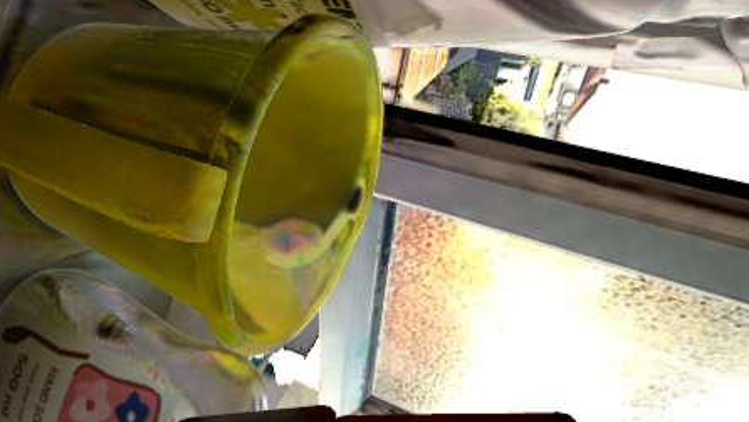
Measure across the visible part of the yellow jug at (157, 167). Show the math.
Actual span ≈ 10.8 cm
Endpoints: (98, 253), (252, 30)
Span in pixels = √((252 − 98)² + (253 − 30)²) = 271 px
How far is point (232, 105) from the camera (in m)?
0.12
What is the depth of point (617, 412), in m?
0.43
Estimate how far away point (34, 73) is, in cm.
17.3
